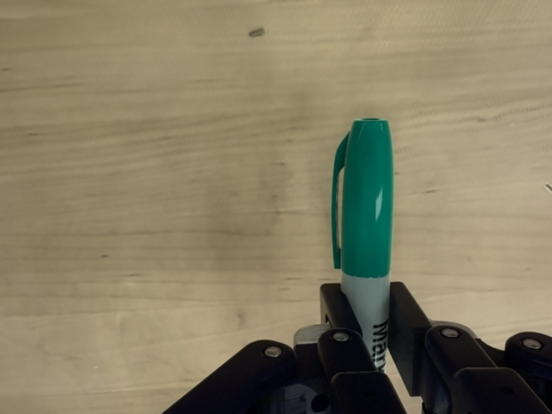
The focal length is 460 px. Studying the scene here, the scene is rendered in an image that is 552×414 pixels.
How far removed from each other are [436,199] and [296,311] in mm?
79

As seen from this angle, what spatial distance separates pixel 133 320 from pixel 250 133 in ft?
0.33

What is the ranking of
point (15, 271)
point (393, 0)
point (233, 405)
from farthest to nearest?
point (15, 271)
point (393, 0)
point (233, 405)

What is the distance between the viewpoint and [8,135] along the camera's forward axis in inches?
7.60

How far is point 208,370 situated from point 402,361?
10.8 centimetres

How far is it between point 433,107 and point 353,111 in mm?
33

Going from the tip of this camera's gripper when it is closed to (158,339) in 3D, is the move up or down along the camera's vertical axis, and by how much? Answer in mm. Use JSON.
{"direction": "down", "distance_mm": 26}

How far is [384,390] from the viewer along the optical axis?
0.09 meters

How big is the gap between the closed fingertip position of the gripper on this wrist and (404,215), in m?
0.05

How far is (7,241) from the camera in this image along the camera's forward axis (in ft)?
0.67

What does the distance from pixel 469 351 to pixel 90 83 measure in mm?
167

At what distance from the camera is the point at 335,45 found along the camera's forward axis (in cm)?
18.4

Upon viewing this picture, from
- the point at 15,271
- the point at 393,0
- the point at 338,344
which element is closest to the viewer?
the point at 338,344

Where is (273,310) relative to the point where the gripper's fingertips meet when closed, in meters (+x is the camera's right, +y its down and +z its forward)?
(-0.032, 0.011, 0.044)

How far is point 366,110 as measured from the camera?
0.621 ft

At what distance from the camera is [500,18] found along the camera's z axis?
0.593 ft

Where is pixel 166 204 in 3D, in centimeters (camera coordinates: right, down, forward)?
(-4.7, -0.1, 19.9)

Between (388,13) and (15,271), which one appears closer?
(388,13)

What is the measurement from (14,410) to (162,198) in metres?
0.13

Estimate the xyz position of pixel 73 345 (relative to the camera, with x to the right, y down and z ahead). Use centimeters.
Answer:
(-9.5, 6.5, 21.6)

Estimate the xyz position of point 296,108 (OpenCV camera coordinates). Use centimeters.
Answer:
(0.9, -4.1, 18.9)

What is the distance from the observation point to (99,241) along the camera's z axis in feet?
0.67

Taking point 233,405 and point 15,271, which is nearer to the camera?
point 233,405

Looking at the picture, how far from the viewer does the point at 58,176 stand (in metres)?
0.20

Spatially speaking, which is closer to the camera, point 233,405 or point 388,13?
point 233,405

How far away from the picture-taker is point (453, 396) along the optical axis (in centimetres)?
10.3

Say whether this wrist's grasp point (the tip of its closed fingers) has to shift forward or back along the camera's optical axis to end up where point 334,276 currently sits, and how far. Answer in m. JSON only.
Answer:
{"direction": "forward", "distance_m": 0.040}
